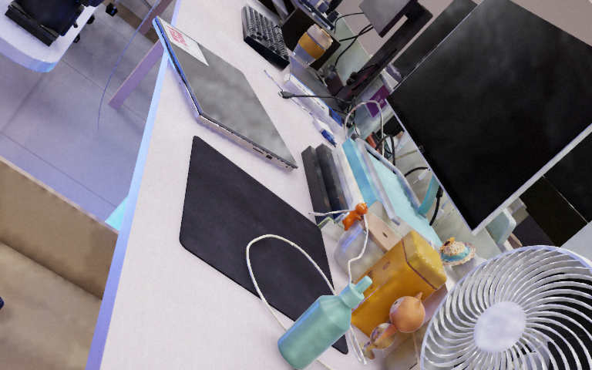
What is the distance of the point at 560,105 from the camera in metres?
0.937

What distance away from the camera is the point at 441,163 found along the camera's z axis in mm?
1085

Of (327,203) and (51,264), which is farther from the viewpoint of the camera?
(327,203)

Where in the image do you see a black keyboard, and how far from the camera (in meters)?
[261,32], 1.816 meters

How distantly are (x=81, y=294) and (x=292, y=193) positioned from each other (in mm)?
379

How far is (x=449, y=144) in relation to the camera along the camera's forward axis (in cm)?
109.8

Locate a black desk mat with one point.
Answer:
(241, 201)

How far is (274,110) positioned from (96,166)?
1103mm

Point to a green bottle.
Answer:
(319, 327)

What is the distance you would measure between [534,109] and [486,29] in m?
0.308

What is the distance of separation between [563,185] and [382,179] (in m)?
0.416

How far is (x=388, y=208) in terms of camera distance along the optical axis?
1.033 m

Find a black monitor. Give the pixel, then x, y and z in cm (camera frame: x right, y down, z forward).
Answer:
(483,137), at (29.6, -7.5, 103.5)

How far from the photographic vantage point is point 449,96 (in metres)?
1.191

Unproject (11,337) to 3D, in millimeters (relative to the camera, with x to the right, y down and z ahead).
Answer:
(-306, 164, 706)

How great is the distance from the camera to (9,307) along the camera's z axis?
736 mm

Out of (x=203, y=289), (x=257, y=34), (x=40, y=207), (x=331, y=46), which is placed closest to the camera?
(x=203, y=289)

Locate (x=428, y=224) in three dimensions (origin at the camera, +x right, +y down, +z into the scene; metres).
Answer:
(0.240, 0.072, 1.191)

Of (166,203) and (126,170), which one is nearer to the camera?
(166,203)

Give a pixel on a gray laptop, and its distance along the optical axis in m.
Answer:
(196, 68), 1.134 m

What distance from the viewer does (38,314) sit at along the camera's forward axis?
2.493ft

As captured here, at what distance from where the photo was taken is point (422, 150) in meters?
1.150
